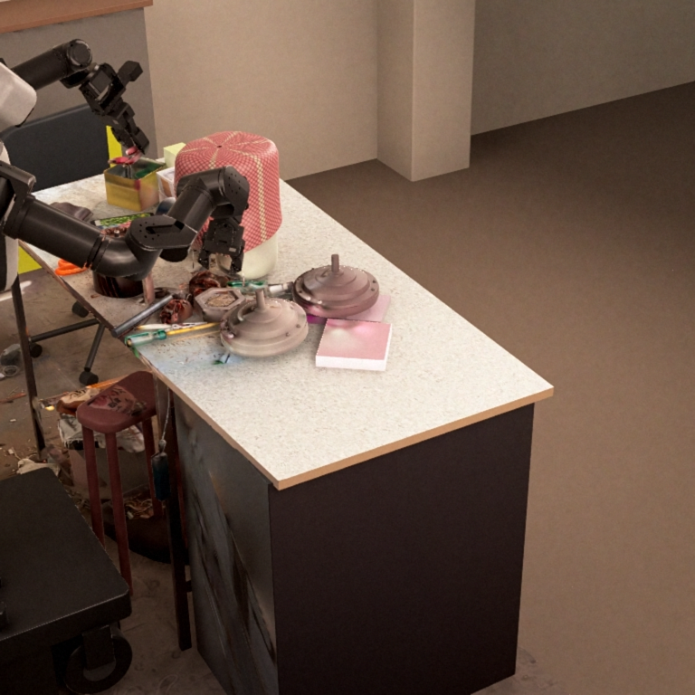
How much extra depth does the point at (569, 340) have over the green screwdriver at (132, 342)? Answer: 1.61m
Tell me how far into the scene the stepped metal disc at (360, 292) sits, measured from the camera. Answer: 3.00m
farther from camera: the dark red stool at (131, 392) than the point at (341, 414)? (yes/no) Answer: yes
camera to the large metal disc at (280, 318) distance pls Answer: 2.91m
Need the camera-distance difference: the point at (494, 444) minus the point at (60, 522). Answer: -0.48m
